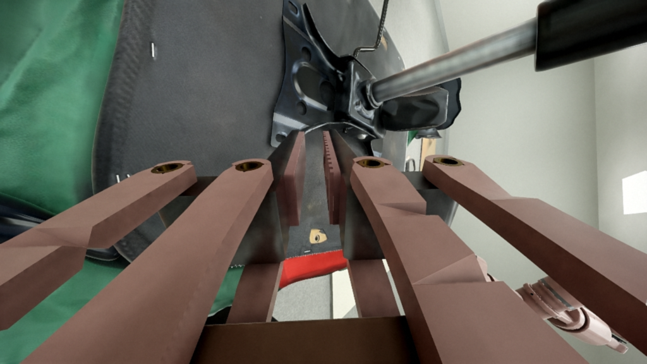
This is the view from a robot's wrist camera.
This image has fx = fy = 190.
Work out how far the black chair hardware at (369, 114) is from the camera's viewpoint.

The camera is separated from the black chair hardware at (369, 114) by 27.1 cm.

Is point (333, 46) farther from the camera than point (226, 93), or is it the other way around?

Seen from the camera, of point (333, 46) and point (226, 93) the further one is point (333, 46).

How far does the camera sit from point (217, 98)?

Point (217, 98) is at a depth of 17.2 cm.

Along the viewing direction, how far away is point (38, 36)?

The depth of point (38, 36) is 13.1 cm.

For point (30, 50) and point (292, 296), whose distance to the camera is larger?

In this photo, of point (30, 50) and point (292, 296), the more distant one is point (292, 296).

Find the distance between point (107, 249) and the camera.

The range from the camera to point (107, 249) is 14.5 cm.

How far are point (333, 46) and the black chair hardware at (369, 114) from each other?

From point (333, 46) to the black chair hardware at (369, 114) it is 12.0 cm.

